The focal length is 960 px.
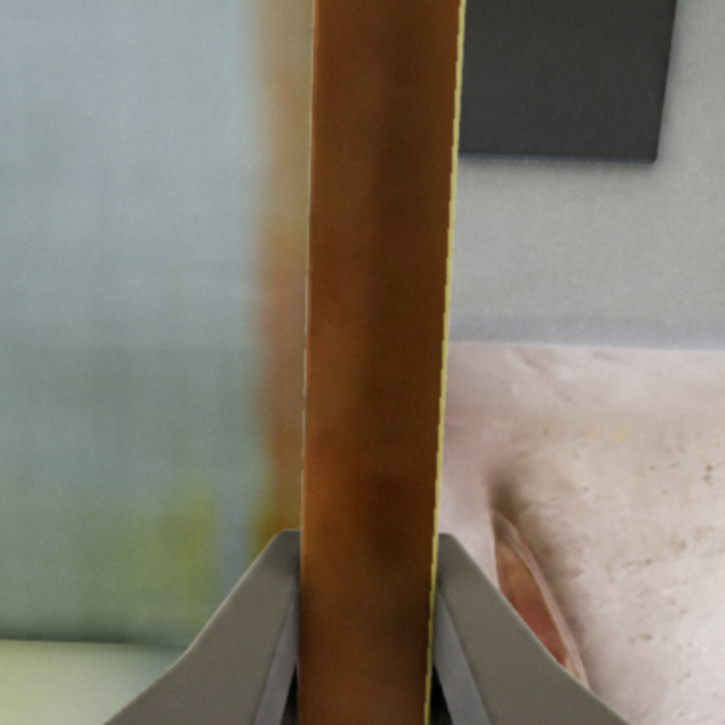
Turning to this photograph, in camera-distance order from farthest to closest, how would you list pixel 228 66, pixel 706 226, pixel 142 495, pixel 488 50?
pixel 706 226 → pixel 488 50 → pixel 142 495 → pixel 228 66

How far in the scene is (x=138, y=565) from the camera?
0.527 ft

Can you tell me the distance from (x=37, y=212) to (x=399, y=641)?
8.4cm

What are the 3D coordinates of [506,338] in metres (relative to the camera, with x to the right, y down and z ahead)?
(0.100, -0.017, 0.666)

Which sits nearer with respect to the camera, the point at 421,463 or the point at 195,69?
the point at 421,463

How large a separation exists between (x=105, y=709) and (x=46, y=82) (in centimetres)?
9.5

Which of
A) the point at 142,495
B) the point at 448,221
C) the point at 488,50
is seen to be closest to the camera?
the point at 448,221

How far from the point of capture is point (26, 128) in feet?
0.45

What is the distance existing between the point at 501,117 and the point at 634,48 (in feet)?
0.29

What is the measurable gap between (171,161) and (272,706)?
3.31 inches

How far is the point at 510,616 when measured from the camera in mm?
87

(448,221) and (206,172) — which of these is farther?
(206,172)

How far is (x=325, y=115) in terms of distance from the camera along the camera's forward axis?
7.9 centimetres

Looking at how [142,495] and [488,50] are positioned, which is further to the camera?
[488,50]

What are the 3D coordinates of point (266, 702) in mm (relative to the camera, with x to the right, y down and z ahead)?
(-7, 26, 75)

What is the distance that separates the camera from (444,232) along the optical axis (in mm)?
82

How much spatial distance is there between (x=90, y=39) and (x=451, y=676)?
9.7cm

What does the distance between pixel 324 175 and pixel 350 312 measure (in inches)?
0.48

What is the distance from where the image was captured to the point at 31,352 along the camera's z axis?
0.485 feet

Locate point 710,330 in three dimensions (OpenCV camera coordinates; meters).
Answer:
(0.237, -0.022, 0.653)

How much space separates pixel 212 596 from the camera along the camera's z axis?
162 mm

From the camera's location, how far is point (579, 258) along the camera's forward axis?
0.64 meters

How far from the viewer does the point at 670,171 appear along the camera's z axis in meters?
0.61
